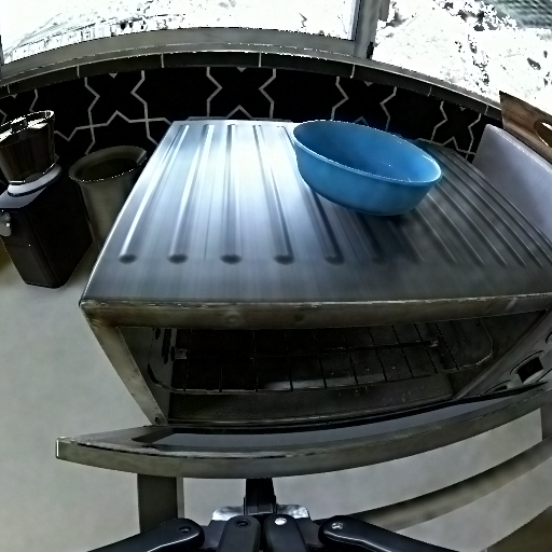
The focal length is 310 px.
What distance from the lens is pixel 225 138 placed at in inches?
11.58

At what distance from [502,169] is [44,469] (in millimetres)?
784

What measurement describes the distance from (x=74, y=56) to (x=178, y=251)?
54.6 cm

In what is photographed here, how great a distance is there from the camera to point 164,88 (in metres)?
0.41

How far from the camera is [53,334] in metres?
0.38

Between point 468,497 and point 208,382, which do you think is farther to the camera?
point 208,382

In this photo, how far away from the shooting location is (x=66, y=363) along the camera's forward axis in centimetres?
34.9

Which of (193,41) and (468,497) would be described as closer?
(468,497)

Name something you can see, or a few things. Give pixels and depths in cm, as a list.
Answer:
- toaster oven (275, 274): 15.7 cm
- wooden tray (522, 114): 34.2 cm
- coffee grinder (53, 207): 38.1 cm
- blue bowl (361, 157): 25.9 cm

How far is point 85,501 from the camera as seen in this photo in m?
0.23

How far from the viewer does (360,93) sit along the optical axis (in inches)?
17.81

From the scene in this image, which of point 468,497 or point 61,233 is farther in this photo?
point 61,233

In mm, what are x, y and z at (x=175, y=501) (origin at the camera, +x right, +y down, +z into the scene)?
(-38, 90, 94)

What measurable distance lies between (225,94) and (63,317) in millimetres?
448

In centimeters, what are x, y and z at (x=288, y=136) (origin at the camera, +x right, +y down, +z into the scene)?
(1.5, -15.3, 31.3)

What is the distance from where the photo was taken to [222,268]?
156 mm

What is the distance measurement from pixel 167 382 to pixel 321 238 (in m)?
0.20

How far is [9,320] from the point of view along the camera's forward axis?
373mm
